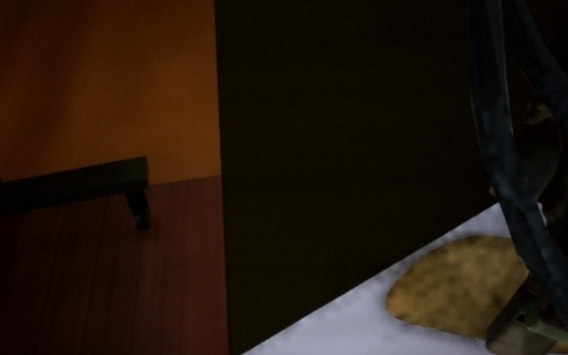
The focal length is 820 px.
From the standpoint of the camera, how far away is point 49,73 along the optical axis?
212.3 cm

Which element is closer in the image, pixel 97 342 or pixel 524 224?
pixel 524 224

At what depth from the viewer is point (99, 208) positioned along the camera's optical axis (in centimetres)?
165.2

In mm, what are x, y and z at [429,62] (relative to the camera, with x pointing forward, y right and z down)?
(518, 92, -72)

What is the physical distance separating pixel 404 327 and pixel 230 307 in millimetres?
80

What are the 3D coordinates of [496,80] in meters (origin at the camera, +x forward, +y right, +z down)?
(0.111, 0.029, -0.013)

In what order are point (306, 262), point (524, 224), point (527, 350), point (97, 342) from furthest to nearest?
point (97, 342), point (306, 262), point (527, 350), point (524, 224)

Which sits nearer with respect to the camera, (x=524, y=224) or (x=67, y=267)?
(x=524, y=224)

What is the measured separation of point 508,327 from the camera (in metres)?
0.294

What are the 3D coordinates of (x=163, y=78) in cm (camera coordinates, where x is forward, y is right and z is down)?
(202.8, -29.6, -24.4)

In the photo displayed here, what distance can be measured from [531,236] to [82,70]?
6.886 ft

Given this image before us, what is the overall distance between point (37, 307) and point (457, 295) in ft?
4.022

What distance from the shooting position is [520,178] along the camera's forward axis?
106 mm

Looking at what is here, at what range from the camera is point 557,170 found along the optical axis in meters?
0.278

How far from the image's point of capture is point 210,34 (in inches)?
85.84

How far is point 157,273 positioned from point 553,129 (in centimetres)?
119.8

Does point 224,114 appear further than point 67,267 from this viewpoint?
No

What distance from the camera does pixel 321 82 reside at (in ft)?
1.692

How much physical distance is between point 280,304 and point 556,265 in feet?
0.897

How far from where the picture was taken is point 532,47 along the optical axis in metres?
0.132

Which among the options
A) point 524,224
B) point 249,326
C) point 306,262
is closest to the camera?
point 524,224

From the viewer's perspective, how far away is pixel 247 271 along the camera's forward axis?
39.0 cm

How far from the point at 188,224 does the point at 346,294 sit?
4.026 feet
